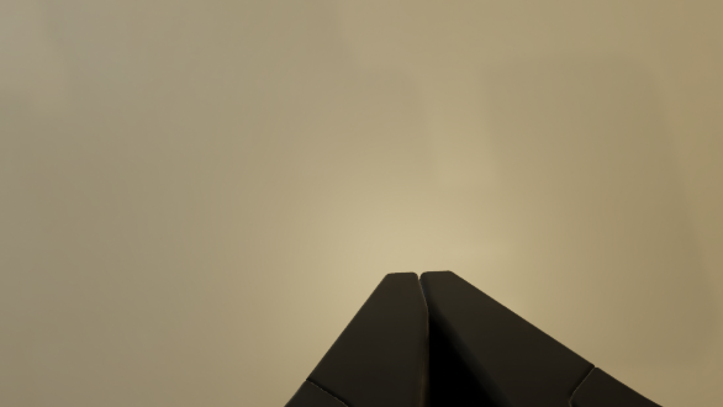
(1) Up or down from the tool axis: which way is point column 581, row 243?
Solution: Down
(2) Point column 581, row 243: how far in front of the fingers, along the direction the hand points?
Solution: 96 mm
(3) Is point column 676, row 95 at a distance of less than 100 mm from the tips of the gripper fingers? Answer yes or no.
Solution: No
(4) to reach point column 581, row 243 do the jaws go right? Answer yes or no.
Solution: Yes
